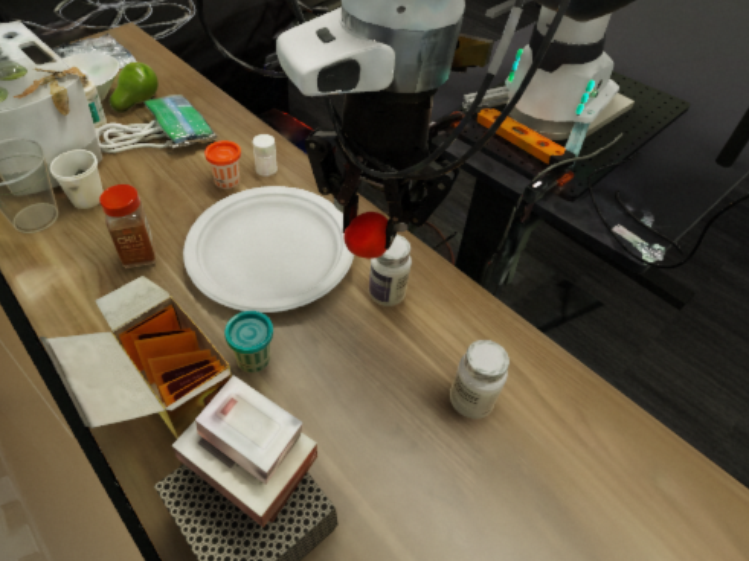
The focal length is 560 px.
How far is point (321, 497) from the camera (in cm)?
46.3
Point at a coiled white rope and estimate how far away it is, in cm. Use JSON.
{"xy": [119, 131], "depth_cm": 90.2}
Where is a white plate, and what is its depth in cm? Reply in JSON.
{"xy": [293, 243], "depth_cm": 74.5}
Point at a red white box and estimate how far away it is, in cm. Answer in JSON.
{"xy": [206, 455], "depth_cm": 43.8}
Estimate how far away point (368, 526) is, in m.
0.503
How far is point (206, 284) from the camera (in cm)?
67.1
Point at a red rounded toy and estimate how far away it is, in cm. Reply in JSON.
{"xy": [365, 234], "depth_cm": 52.6}
